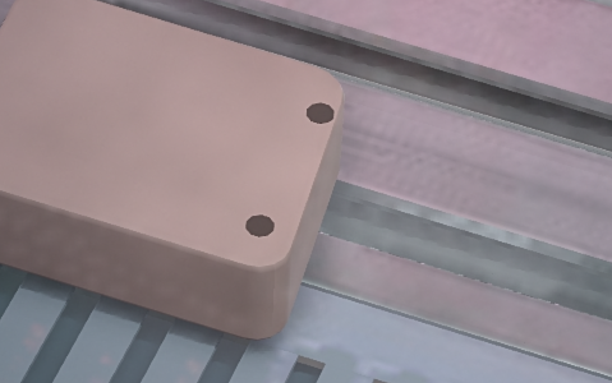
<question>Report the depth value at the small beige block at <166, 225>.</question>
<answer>about 50.9 cm</answer>
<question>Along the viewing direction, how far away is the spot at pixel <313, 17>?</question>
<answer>about 57.0 cm</answer>
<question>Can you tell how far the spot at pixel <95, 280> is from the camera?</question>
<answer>about 51.8 cm</answer>
